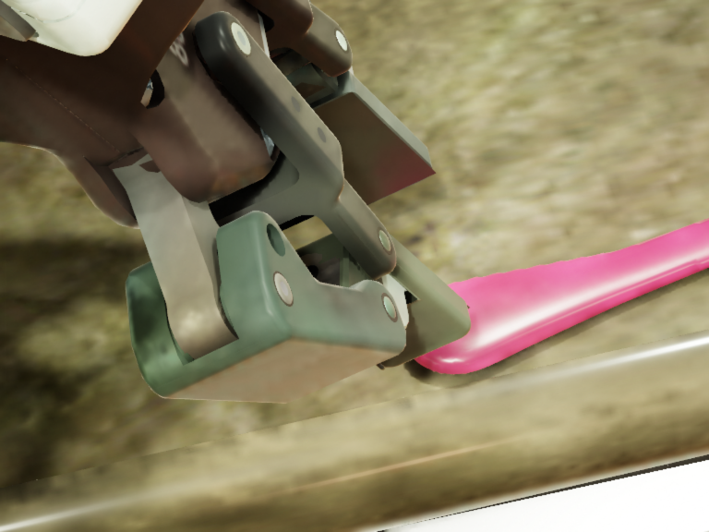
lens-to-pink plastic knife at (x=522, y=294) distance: 511mm
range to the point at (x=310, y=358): 392mm
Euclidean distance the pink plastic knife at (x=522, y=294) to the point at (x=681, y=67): 80mm
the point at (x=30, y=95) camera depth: 358mm
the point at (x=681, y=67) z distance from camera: 554mm
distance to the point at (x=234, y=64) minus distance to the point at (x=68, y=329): -128mm
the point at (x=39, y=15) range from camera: 277mm
